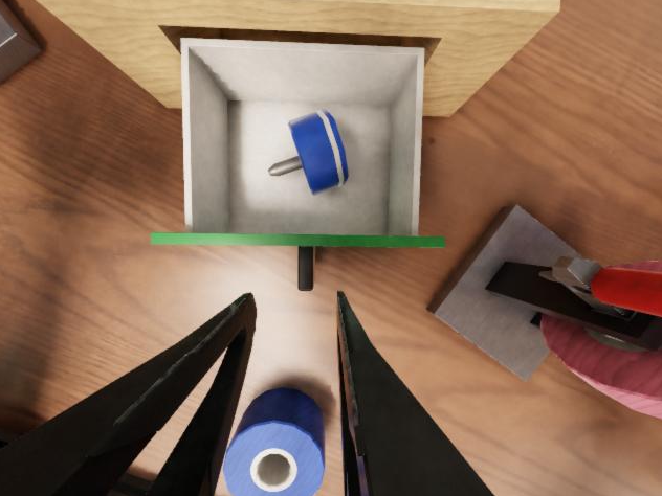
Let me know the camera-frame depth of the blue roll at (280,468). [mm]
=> Estimated at 158 millimeters.
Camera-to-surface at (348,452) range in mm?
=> Around 63 millimeters.
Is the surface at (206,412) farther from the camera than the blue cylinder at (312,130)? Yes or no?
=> No
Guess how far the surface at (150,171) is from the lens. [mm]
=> Its depth is about 166 millimeters.
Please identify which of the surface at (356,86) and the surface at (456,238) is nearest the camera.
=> It's the surface at (356,86).
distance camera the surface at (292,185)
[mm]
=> Estimated at 158 millimeters.
